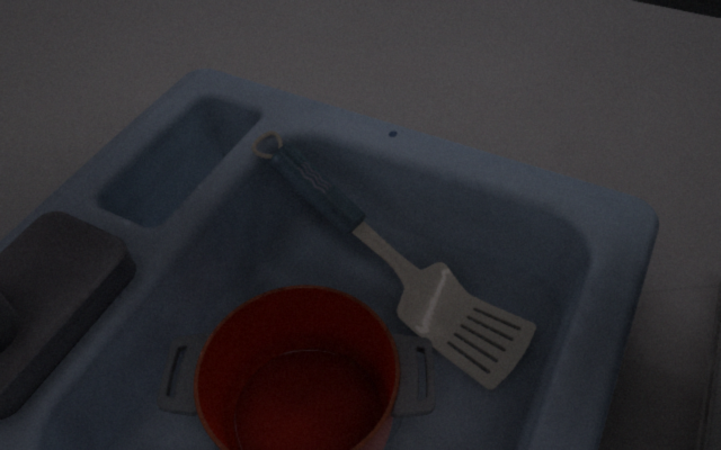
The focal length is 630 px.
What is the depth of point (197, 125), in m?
0.375
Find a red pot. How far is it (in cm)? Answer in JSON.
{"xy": [346, 359], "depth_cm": 32.1}
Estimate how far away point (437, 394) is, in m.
0.310
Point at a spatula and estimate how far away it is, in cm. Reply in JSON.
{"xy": [430, 296], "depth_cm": 33.3}
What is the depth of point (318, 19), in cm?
60.3
